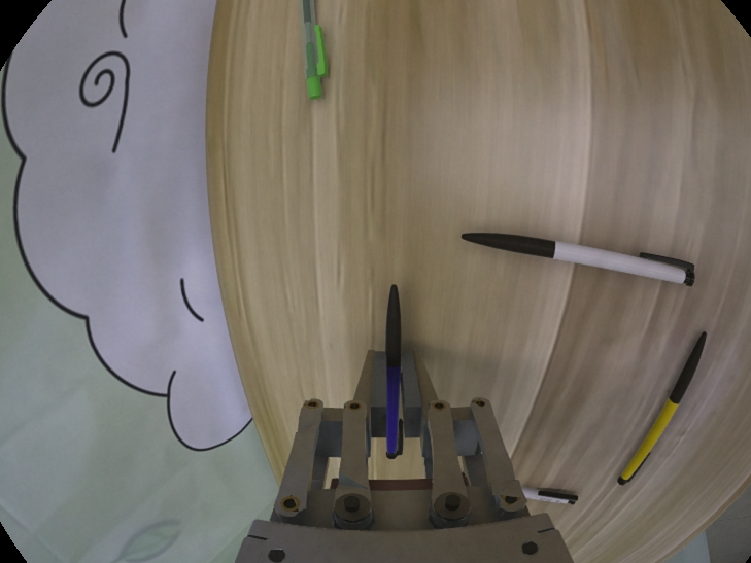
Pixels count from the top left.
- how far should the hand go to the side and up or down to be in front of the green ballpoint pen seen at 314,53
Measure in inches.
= left: 2.0; up: 8.2
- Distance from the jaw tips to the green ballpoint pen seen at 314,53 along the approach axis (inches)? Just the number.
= 0.6
